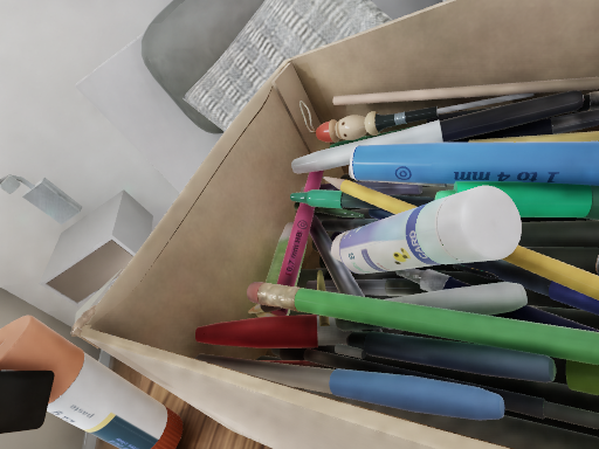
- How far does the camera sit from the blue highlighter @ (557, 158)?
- 144 mm.
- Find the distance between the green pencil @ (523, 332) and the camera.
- 107 mm.
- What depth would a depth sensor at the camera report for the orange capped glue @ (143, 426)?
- 196 mm.
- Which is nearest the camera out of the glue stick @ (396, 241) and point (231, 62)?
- The glue stick @ (396, 241).
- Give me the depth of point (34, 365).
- 159 mm.
